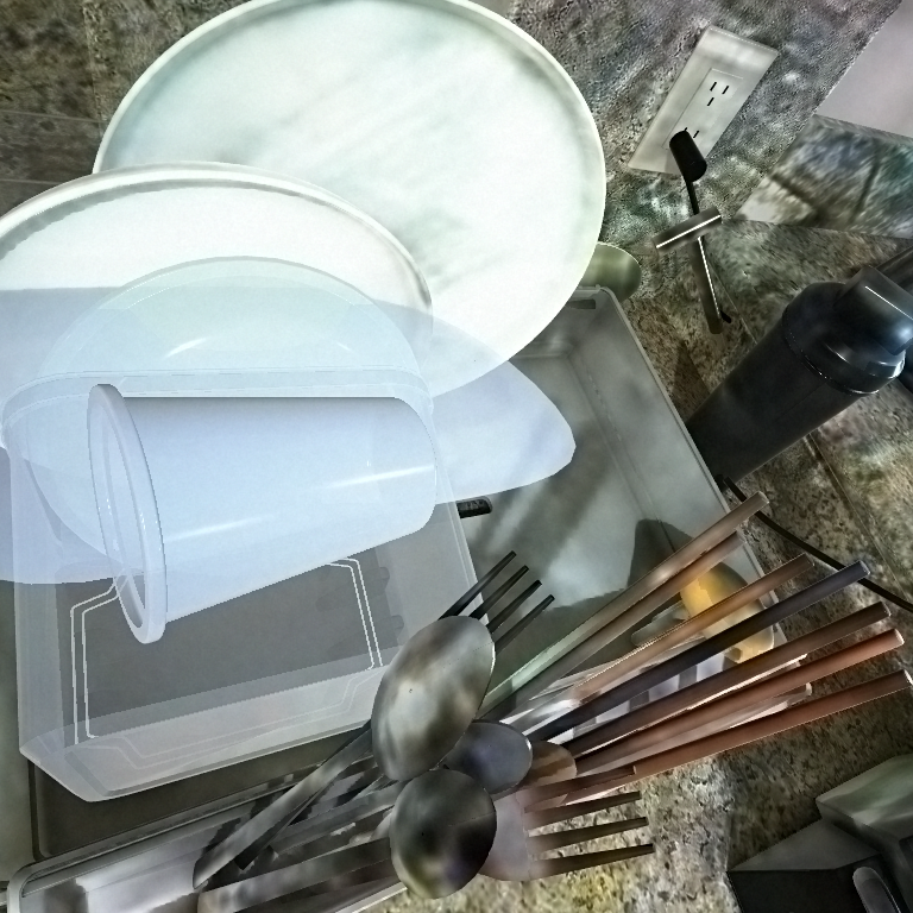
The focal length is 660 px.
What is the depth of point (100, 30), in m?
0.346
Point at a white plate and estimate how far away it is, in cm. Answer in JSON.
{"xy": [171, 209], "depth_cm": 25.3}
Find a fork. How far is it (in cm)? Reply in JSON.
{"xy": [507, 844], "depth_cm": 21.5}
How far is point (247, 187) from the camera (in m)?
0.257
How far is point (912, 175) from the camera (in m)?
0.691
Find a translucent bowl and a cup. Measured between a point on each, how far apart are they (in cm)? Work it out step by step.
Translucent bowl: pixel (212, 287), depth ≈ 27.3 cm
Cup: pixel (239, 497), depth ≈ 18.2 cm
Gap in the image plane ≈ 9.6 cm
Depth gap = 27.3 - 18.2 = 9.1 cm
Straight-line distance = sqrt(gap in the image plane^2 + depth gap^2) = sqrt(9.6^2 + 9.1^2) = 13.2 cm
